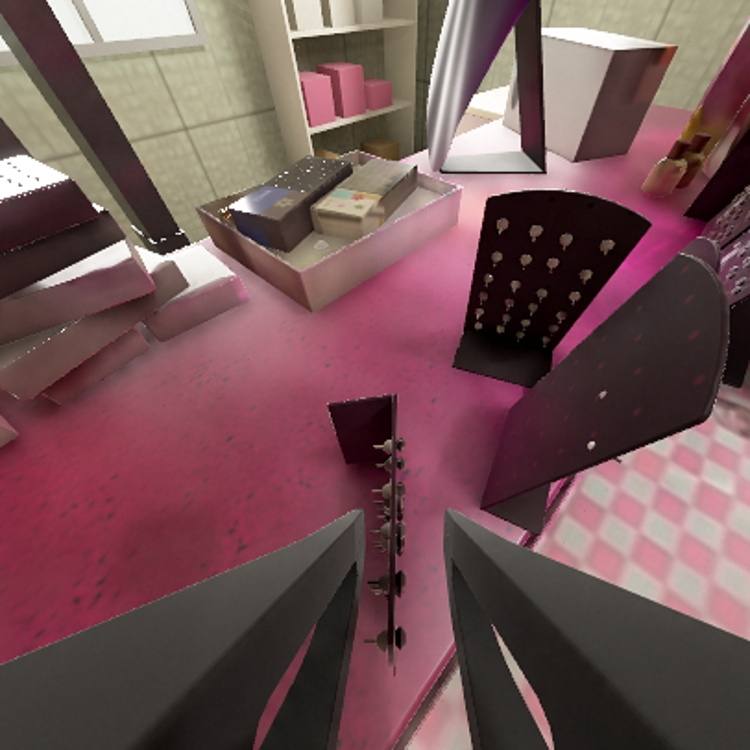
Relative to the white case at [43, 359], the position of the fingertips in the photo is lower.
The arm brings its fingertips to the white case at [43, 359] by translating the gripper 18 centimetres to the left, 5 centimetres up and 7 centimetres forward.
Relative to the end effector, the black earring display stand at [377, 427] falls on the left.
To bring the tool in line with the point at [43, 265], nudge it left.
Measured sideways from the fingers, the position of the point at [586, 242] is 7 centimetres to the right.
